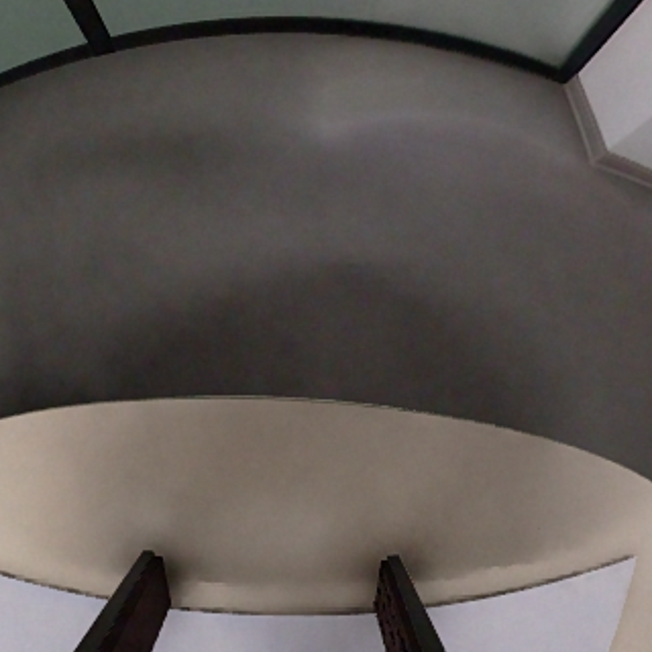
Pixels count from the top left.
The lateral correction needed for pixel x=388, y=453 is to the right.
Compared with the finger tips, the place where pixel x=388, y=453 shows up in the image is higher.
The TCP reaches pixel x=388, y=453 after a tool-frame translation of 34 mm to the right, 39 mm up and 10 mm forward.
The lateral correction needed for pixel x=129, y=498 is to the left.
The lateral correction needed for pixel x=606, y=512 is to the right.
